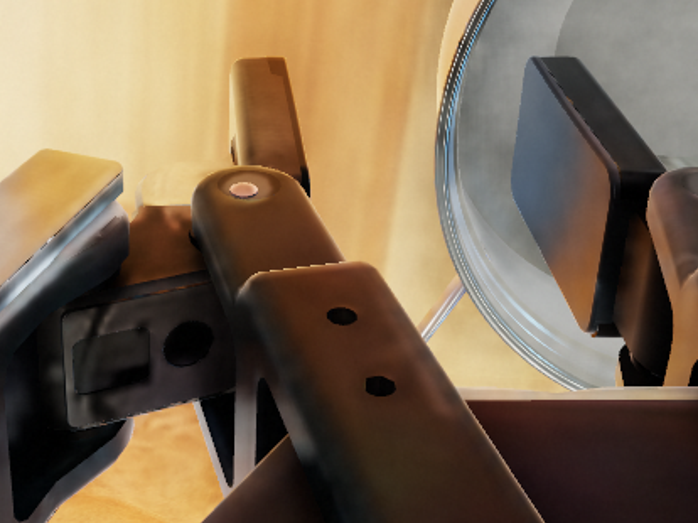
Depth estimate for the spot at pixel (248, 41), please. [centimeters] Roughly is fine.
19 centimeters

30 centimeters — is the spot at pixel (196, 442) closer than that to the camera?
yes

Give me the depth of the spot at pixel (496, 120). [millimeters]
199 millimeters

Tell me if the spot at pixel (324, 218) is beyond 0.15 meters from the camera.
yes

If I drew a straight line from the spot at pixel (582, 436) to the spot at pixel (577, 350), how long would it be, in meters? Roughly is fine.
0.10 meters

